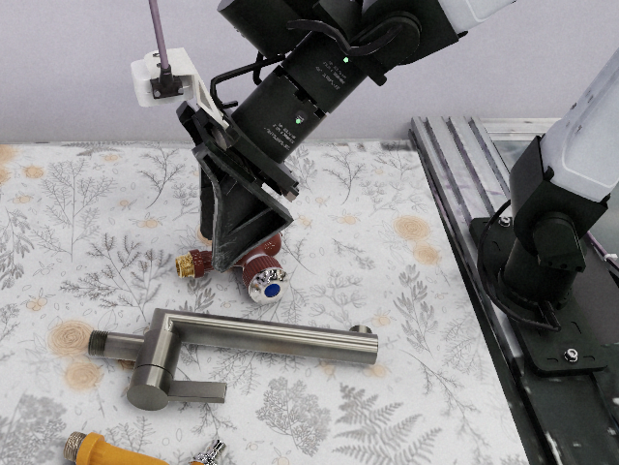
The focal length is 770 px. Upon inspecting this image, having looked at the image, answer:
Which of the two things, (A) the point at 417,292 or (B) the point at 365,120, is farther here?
(B) the point at 365,120

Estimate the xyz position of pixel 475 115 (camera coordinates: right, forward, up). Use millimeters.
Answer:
(213, 984, 149)

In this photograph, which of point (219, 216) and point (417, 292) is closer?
point (219, 216)

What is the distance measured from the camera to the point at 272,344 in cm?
64.6

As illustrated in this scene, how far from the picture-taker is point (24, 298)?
2.228 ft

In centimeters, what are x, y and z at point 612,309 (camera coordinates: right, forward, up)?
(29.3, 74.1, -7.4)

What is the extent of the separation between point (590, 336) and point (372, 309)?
0.653ft

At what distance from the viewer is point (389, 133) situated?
3.215 ft

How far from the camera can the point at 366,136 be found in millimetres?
977

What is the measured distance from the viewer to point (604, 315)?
734mm

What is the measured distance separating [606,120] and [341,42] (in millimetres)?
216

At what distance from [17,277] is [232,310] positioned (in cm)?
19.8

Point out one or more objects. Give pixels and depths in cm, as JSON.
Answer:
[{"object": "grey metal faucet", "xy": [160, 389], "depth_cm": 58.8}]

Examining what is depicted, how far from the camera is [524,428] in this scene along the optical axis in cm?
64.6

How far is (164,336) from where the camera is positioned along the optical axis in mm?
623

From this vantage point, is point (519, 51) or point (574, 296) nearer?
point (574, 296)

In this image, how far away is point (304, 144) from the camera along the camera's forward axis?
2.949 ft

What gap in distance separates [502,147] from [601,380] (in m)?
0.351
